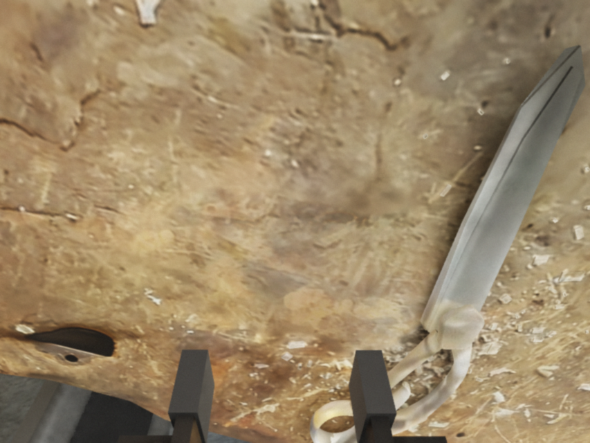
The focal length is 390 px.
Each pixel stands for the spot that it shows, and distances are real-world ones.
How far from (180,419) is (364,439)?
0.149 feet

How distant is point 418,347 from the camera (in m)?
0.224

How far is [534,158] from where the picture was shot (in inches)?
5.89

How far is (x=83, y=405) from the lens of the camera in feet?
1.598

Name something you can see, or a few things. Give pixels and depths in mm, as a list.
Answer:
- cream handled shears (454,302): 200 mm

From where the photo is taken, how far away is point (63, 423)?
1.505 feet

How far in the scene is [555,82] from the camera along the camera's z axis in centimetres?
13.4

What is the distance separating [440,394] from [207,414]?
0.199 m

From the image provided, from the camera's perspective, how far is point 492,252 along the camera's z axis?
178 millimetres

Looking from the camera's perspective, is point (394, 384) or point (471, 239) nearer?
point (471, 239)

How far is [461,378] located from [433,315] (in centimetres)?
5.7

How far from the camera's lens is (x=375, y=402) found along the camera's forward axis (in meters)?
0.093

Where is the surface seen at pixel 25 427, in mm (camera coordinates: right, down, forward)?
(-358, 273, 503)

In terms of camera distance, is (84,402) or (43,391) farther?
(43,391)

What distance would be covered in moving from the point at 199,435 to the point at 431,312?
0.150 meters

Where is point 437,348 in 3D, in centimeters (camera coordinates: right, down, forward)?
(7.8, 7.0, 21.8)

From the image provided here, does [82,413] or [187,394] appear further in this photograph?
[82,413]

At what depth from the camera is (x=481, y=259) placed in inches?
7.10
